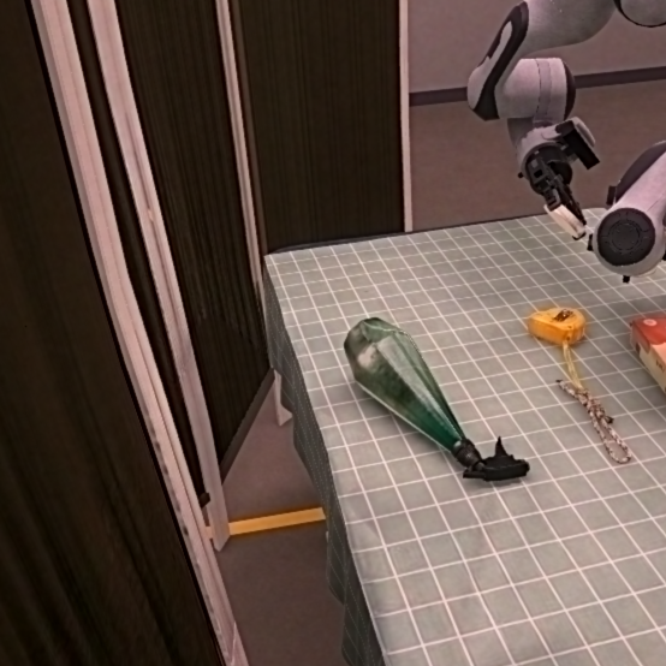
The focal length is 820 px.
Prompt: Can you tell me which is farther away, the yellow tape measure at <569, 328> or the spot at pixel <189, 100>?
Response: the spot at pixel <189, 100>

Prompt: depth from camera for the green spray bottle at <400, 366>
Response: 1.09 meters

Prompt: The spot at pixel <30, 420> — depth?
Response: 0.66 meters

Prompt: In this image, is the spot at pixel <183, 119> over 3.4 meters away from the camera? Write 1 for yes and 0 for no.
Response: 0

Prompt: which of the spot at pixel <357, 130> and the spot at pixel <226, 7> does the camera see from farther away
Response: the spot at pixel <357, 130>

